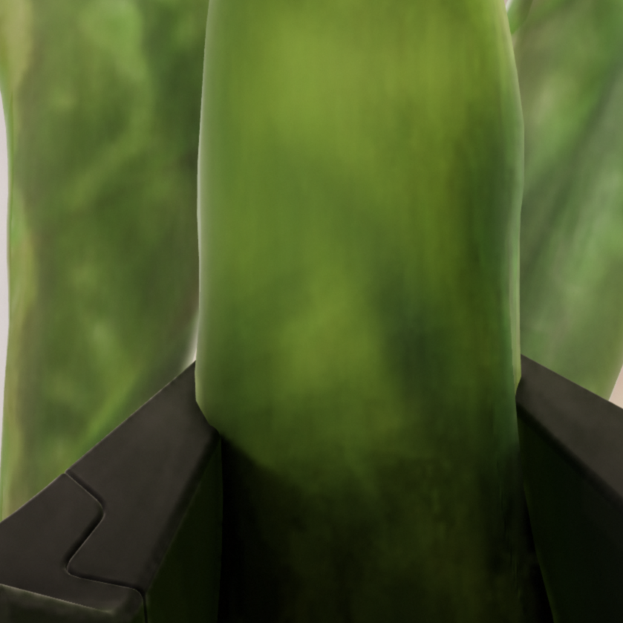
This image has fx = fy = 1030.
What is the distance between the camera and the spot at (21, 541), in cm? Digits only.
6.8
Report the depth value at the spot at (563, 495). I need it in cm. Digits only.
8.2
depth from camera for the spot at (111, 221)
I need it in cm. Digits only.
15.3
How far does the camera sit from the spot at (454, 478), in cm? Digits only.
7.9
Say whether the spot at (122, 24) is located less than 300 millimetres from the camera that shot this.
yes
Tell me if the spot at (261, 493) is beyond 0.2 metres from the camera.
no
